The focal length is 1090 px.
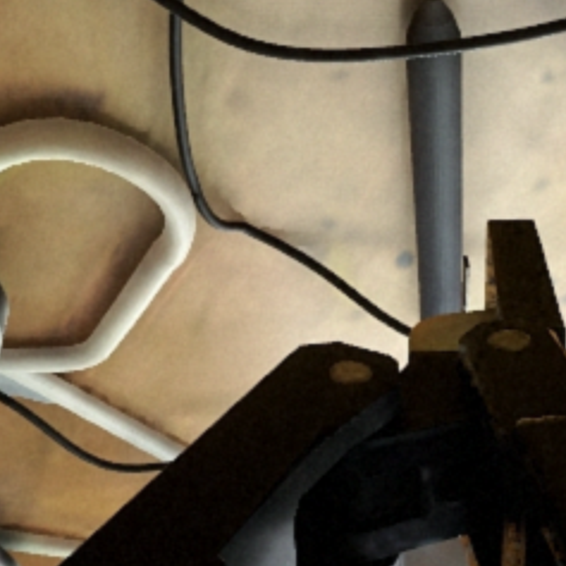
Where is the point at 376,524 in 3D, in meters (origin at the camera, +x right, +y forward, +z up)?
(0.010, 0.120, -0.026)

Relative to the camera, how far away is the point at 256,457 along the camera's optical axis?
10.4 cm

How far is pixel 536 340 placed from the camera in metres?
0.121

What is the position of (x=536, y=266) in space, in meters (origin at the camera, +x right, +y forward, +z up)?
(0.034, 0.145, 0.002)

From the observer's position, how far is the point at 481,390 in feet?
0.372

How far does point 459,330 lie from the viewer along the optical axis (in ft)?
0.446

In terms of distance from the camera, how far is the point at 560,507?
8.8cm

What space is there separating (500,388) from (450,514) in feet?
0.059

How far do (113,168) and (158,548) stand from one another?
162 millimetres

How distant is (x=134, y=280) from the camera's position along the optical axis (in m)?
0.289

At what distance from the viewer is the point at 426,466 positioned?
118 mm

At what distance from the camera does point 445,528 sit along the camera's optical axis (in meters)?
0.123

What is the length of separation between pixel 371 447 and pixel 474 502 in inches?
0.61

